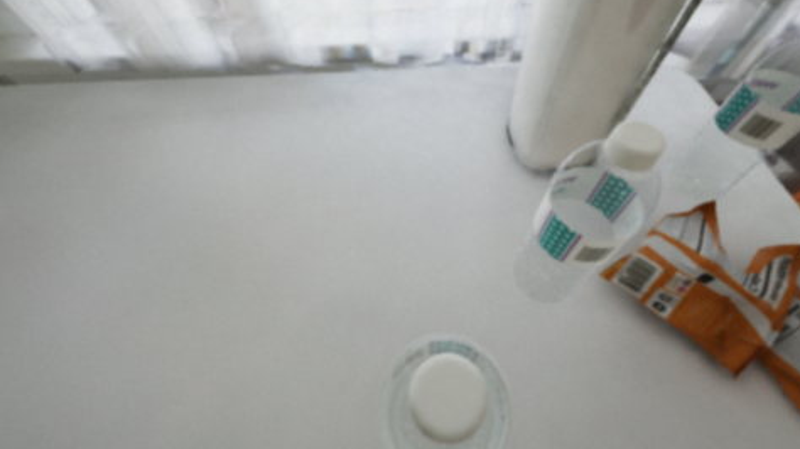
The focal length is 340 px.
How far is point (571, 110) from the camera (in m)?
0.342
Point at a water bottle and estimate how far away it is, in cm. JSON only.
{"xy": [792, 98], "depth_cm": 27.4}
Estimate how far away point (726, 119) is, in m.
0.321
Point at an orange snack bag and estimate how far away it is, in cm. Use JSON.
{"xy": [748, 324], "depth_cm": 29.0}
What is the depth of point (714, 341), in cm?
29.7
